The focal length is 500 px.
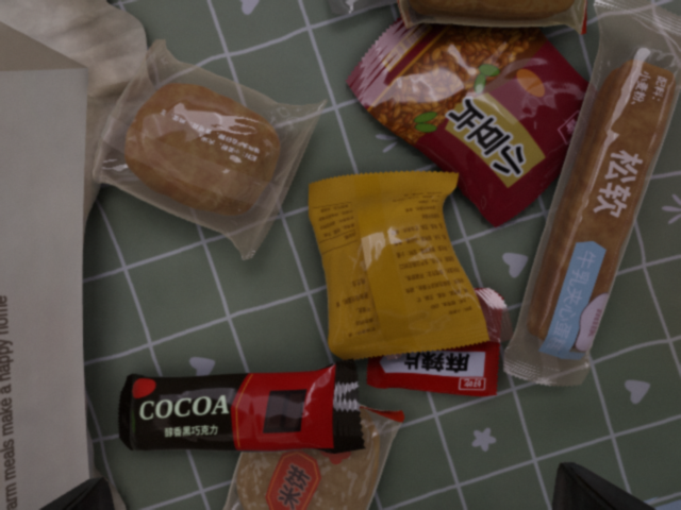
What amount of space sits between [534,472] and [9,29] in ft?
1.286

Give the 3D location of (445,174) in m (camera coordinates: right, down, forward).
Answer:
(0.060, -0.046, 0.284)

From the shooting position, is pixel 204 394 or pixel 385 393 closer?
pixel 204 394

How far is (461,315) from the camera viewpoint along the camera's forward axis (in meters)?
0.264

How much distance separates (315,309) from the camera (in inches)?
11.69

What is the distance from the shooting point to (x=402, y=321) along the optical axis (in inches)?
10.28

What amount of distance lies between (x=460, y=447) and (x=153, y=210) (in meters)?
0.234

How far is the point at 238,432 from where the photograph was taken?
10.65 inches

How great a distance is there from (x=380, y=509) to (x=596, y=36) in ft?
1.020

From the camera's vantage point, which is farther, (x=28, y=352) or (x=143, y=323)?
(x=143, y=323)

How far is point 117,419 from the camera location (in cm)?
30.1

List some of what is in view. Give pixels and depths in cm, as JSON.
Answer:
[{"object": "yellow snack packet", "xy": [383, 215], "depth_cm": 26.0}, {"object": "chocolate bar", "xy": [322, 392], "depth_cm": 26.4}, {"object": "wrapped bun", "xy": [228, 148], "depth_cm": 24.8}, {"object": "long wrapped breadstick", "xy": [565, 336], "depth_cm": 26.3}]

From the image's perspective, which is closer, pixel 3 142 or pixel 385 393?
pixel 3 142

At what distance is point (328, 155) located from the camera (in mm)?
294

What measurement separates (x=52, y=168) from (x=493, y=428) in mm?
289

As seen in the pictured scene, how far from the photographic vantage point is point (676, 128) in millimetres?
295

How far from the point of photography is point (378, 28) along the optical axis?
28.9 centimetres

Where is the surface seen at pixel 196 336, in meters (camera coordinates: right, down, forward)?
(-0.086, 0.049, 0.297)
